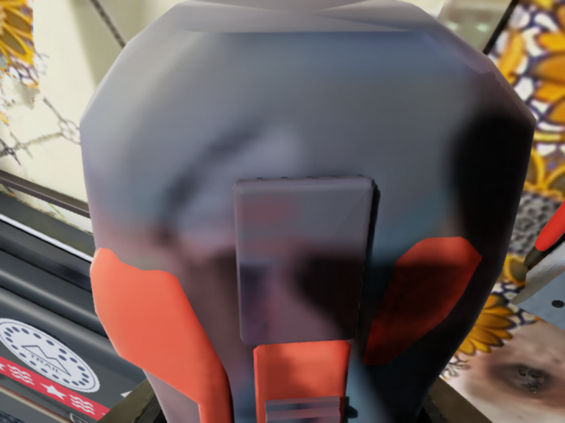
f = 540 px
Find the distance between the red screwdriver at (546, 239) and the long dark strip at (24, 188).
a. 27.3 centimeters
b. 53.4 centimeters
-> a.
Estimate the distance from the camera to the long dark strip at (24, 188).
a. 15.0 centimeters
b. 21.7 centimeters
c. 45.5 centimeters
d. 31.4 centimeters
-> d.
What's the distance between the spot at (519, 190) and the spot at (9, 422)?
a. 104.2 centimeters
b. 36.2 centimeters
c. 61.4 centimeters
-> c.
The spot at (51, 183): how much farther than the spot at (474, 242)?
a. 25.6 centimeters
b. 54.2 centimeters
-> a.
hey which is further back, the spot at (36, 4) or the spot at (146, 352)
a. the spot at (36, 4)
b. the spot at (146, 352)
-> a.
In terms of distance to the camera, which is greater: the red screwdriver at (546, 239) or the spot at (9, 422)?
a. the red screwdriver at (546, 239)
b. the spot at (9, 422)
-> b.
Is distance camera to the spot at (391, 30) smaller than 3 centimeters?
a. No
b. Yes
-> a.
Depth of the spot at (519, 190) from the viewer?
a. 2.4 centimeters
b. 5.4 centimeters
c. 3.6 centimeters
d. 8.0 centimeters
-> b.
